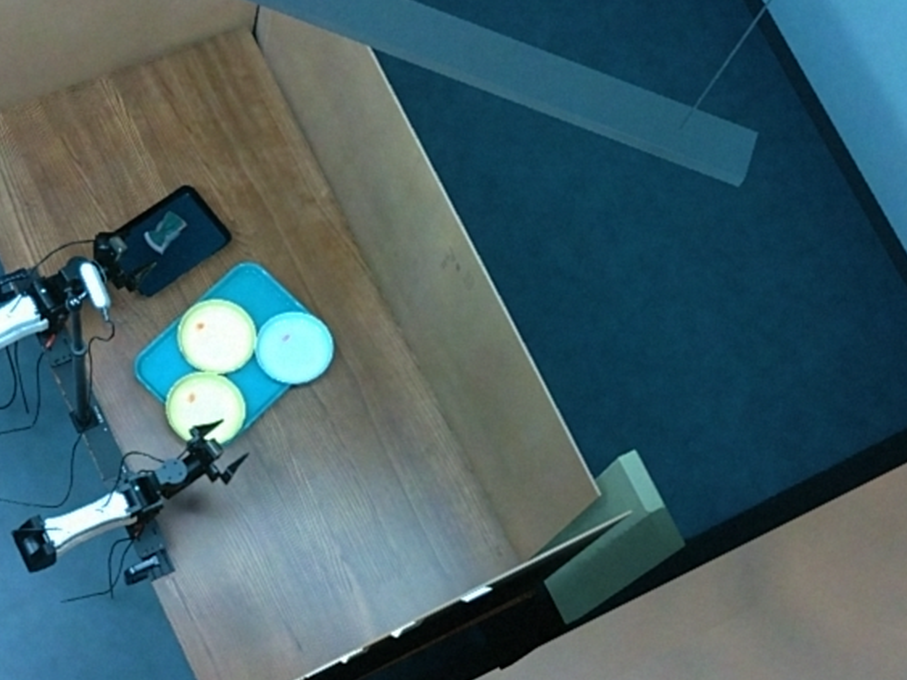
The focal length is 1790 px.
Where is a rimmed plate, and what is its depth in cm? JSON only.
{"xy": [284, 342], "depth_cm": 430.4}
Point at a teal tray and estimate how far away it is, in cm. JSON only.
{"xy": [256, 282], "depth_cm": 434.3}
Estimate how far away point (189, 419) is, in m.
4.20
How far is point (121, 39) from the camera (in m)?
4.30
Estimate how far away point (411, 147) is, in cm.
377.2
